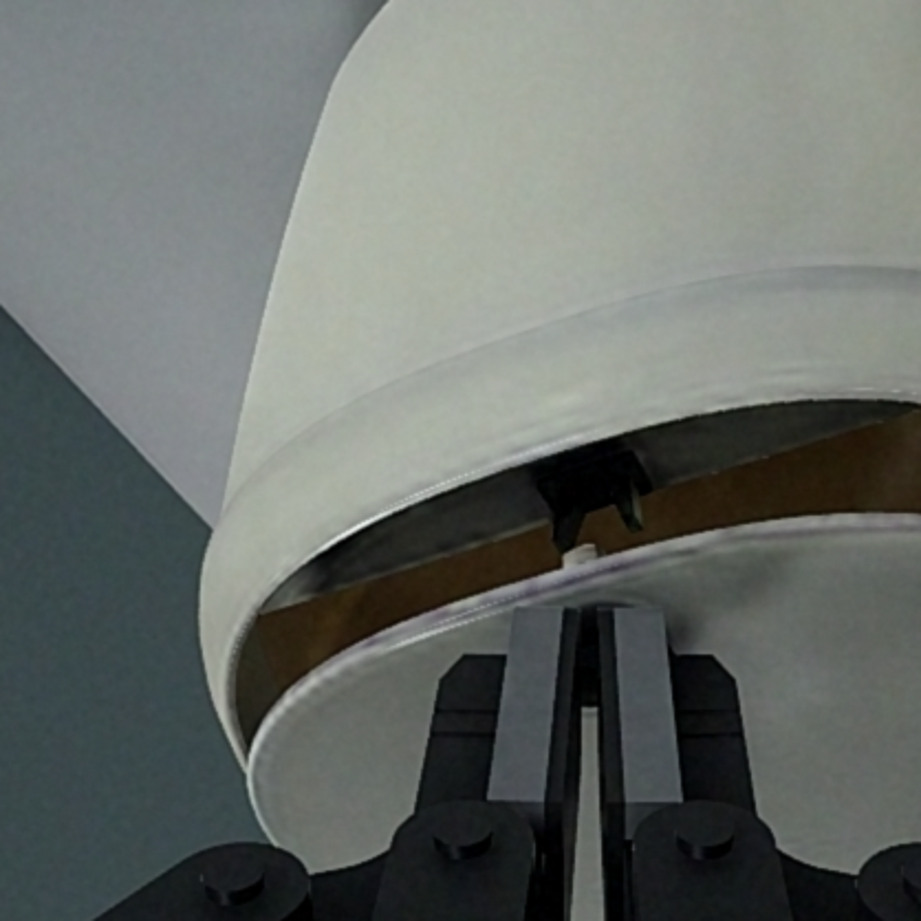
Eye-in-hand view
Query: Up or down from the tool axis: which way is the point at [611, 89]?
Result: The gripper should go up.
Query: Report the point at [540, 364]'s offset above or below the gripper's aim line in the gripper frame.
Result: Shift 2.7 centimeters up.
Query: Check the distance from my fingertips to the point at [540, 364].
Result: It measures 4.0 centimeters.
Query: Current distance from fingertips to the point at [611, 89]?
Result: About 8.7 centimeters from the point at [611, 89].
